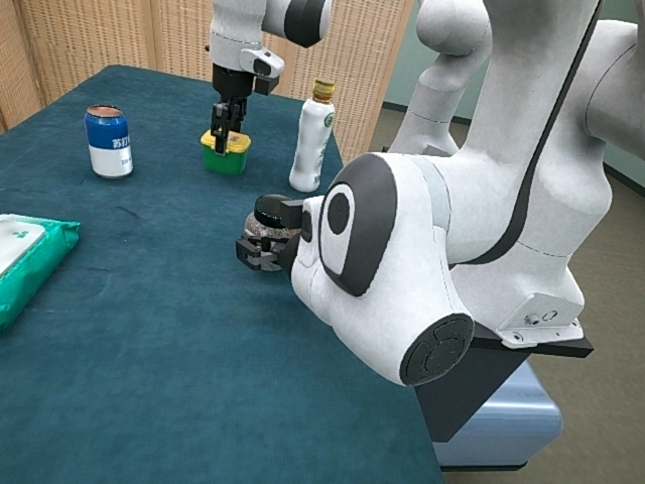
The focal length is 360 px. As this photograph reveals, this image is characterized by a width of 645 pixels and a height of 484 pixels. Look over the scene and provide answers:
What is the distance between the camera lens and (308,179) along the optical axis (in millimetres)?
735

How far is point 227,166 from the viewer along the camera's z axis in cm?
73.6

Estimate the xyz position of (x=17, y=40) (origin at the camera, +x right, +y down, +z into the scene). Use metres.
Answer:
(-1.129, -0.745, 1.316)

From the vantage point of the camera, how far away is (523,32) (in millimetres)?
245

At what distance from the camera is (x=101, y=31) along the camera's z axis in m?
1.398

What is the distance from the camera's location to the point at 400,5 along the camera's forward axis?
1.483 meters

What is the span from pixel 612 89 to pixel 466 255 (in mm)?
241

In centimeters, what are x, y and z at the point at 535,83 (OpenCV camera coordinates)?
(15.3, -11.4, 25.5)

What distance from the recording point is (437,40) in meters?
0.716

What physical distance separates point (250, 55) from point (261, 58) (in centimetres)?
1.9

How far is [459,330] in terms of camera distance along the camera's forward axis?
25.1 centimetres

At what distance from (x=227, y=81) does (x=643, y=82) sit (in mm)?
573

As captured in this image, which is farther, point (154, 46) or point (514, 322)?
point (154, 46)

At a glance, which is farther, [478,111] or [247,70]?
[247,70]

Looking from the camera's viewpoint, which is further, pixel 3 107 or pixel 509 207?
pixel 3 107

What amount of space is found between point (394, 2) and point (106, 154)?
4.522ft

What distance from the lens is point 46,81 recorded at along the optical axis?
150.2 centimetres
